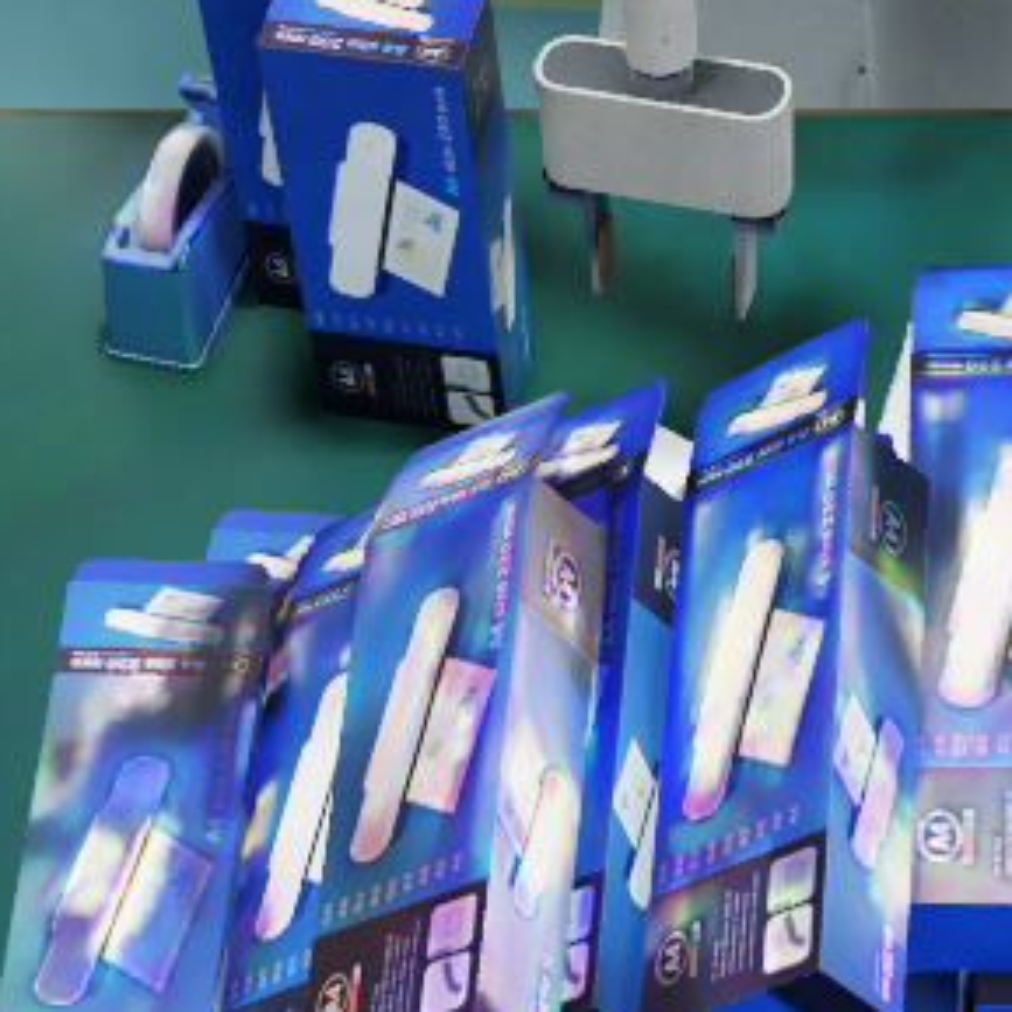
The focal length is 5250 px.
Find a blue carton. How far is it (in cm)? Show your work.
Position in the image: (421, 243)
Edges: (287, 207), (513, 178)
Size in pixels = √((513 - 287)² + (207 - 178)²) = 228 px
Real size ≈ 14.3 cm
Depth = focal length · real size / size in pixels = 5250 · 14.3 / 228 = 329.3 cm
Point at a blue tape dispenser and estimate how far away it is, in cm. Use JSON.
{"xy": [187, 281], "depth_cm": 340.9}
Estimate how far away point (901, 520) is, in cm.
292.3
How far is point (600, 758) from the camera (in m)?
2.906
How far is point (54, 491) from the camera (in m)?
3.417
